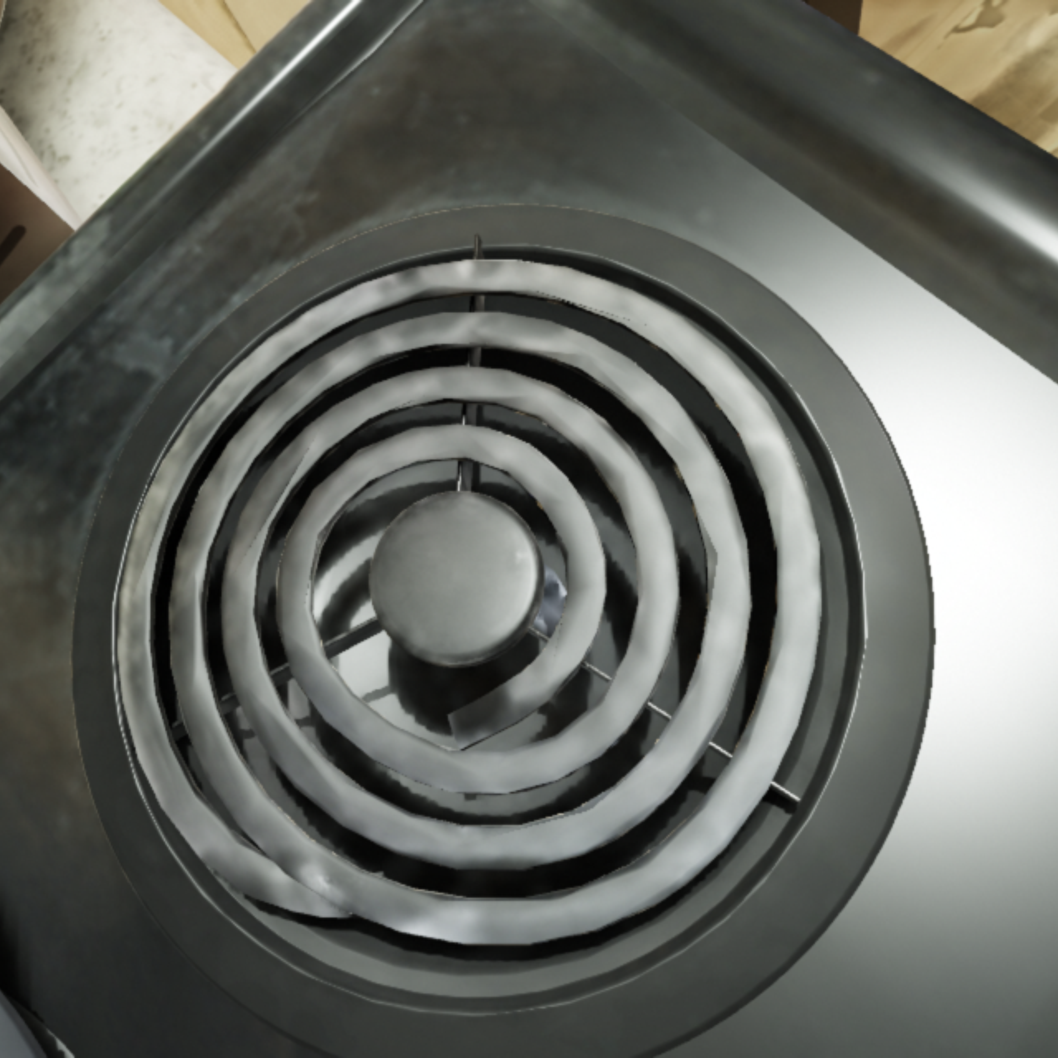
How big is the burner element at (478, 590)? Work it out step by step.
Real size ≈ 14.7 cm
Edges: (127, 552), (819, 627)
Size in the image = √((819 - 127)² + (627 - 552)²) = 696 px
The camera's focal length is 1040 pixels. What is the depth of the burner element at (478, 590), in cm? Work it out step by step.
Depth = focal length · real size / size in the image = 1040 · 14.7 / 696 = 22.0 cm
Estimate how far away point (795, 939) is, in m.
0.192
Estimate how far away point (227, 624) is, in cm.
22.4
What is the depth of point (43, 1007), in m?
0.227
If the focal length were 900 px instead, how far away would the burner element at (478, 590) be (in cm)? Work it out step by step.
Depth = focal length · real size / size in the image = 900 · 14.7 / 696 = 19.0 cm
